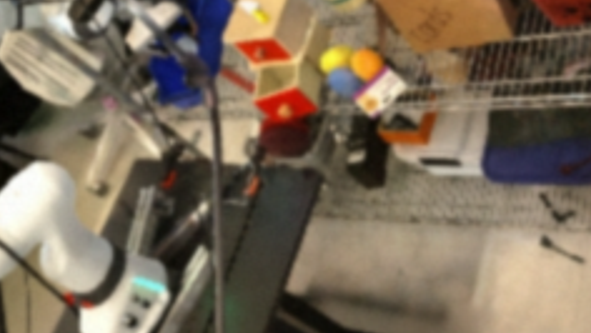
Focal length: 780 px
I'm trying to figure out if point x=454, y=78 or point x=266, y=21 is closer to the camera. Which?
Point x=266, y=21.
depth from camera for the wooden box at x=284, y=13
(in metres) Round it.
1.7 meters.
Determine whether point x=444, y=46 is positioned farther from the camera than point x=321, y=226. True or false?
False.
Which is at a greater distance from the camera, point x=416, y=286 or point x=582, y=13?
Point x=416, y=286.
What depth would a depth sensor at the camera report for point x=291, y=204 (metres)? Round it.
1.6 meters.
